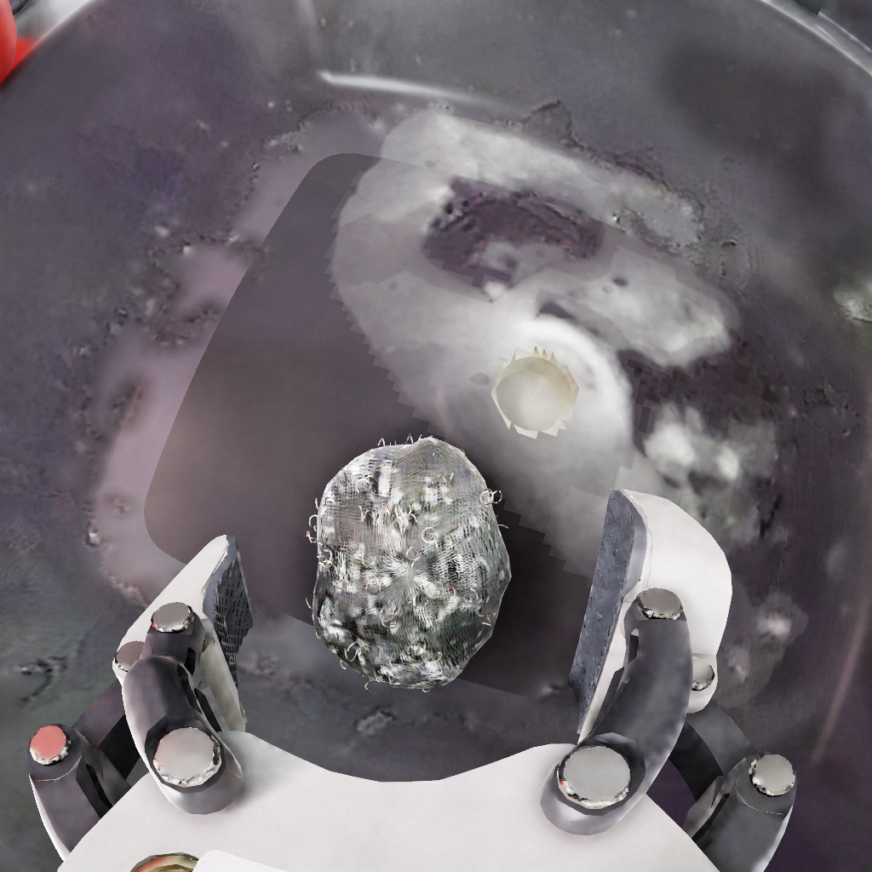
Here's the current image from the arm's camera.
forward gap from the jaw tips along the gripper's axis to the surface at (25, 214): 2 centimetres
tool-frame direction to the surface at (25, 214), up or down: up
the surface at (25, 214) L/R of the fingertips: left
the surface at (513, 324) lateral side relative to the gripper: right
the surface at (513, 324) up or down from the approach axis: up
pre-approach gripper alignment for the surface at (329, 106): 5 centimetres left; 16 centimetres up
